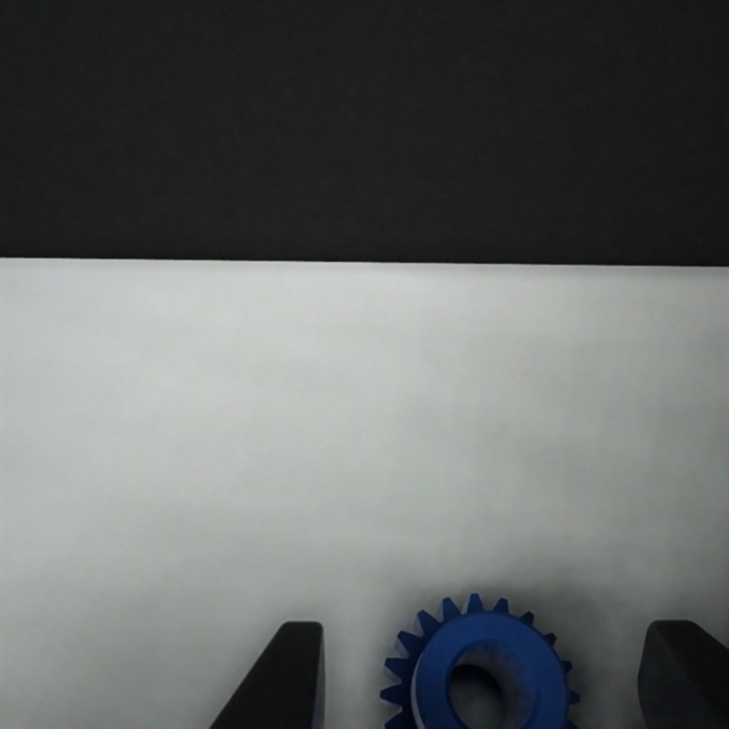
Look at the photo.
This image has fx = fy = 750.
Estimate how far from the lens the spot at pixel 343,211 is. Tell me briefly.
13.7 cm or so.
Find the depth of the spot at pixel 139,604. Tell me briefly.
About 9.9 cm from the camera.
Taking the spot at pixel 15,581 as the reference, how far behind it is the spot at pixel 60,263 in depth? Tell me briefly.
2.4 cm farther.
Estimate how far from the lens the spot at pixel 177,189 is. Tell me briefly.
Approximately 13.9 cm.
Distance between the spot at pixel 627,67 and the spot at pixel 15,581 please
Tell me briefly.
14.5 cm
Checking: how far is the spot at pixel 192,191 from the spot at pixel 343,211? Answer in a sentence.
My estimate is 2.8 cm.
